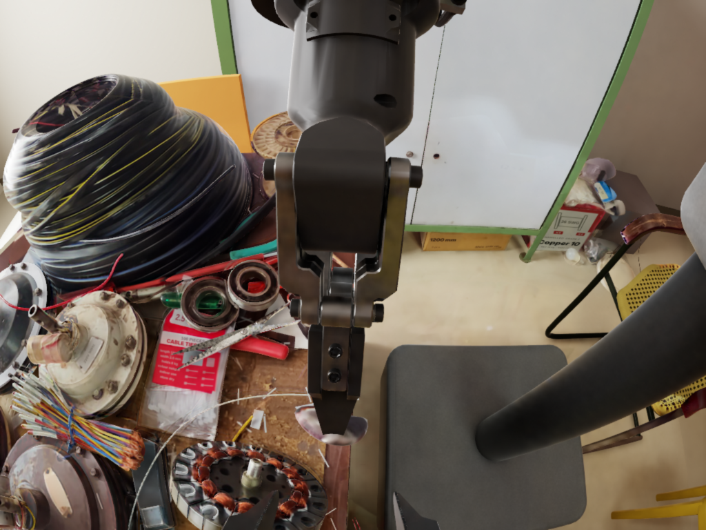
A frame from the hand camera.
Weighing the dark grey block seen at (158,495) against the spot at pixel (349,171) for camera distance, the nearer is the spot at pixel (349,171).
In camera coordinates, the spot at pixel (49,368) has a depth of 0.275 meters.
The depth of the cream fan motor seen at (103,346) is 0.297 meters.
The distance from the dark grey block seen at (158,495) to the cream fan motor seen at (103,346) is 0.164 meters.
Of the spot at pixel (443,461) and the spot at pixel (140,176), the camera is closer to the spot at pixel (140,176).
